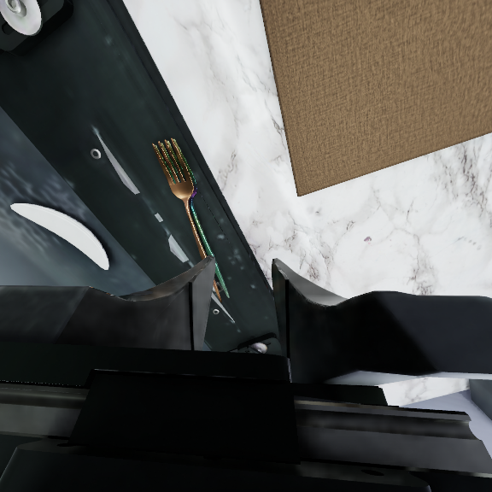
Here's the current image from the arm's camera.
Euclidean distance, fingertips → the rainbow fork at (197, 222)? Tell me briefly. The fingertips are 0.099 m from the rainbow fork at (197, 222).
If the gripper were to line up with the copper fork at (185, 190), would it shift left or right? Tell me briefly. Hmm, left.
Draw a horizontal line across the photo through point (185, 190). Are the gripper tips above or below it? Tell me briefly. In the photo, the gripper tips are below point (185, 190).
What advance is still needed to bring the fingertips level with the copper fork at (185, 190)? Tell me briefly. Still 0.092 m.
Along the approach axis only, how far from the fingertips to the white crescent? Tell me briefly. About 0.059 m.
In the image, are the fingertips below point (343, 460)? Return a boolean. False.
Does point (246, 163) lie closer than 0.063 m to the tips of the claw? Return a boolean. False
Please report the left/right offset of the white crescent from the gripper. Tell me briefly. 0.208 m left or so.
